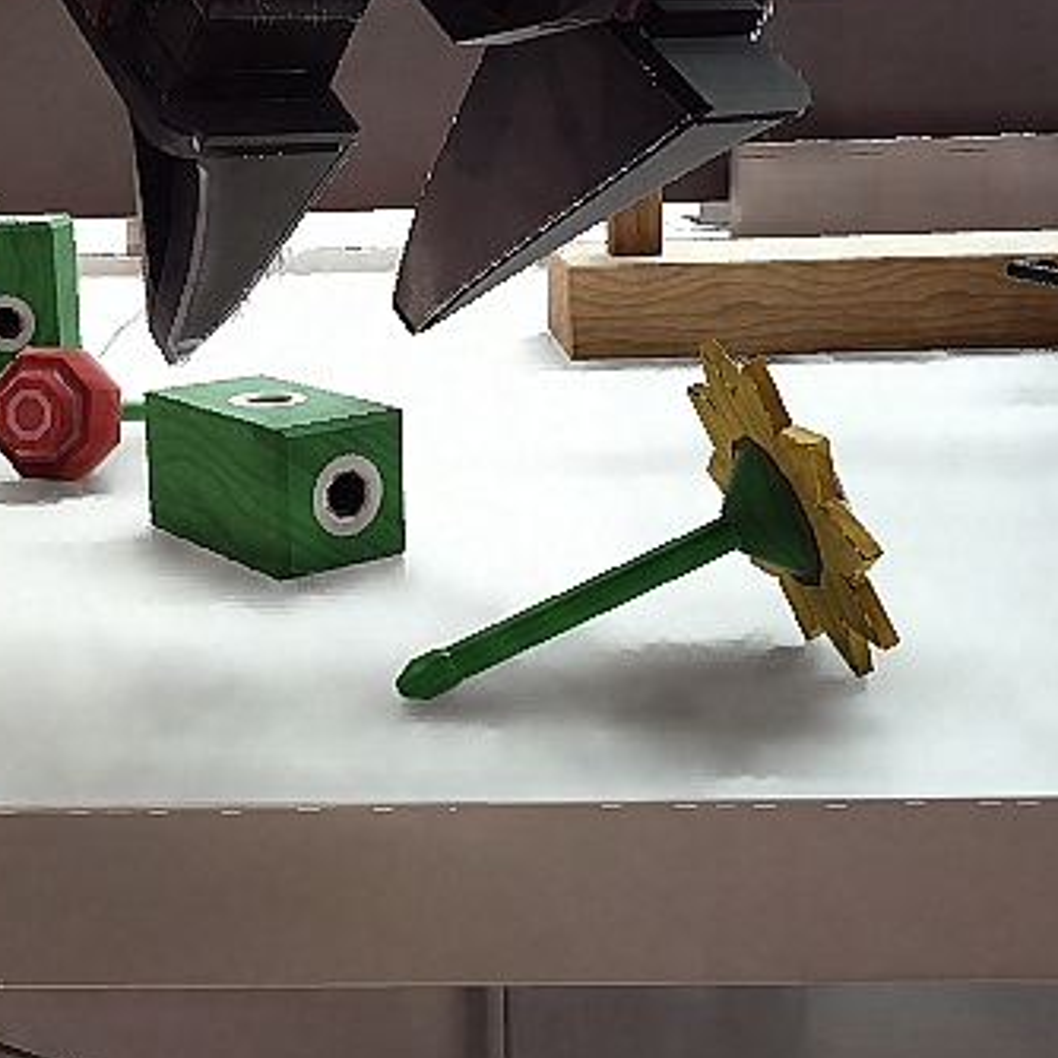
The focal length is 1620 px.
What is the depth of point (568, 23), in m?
0.233
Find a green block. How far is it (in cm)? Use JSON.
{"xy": [337, 479], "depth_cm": 30.4}
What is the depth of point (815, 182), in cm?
83.5
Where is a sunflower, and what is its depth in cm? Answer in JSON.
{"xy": [787, 527], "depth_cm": 23.0}
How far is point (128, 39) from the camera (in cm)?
21.1
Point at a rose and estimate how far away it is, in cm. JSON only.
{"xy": [30, 400], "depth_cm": 36.1}
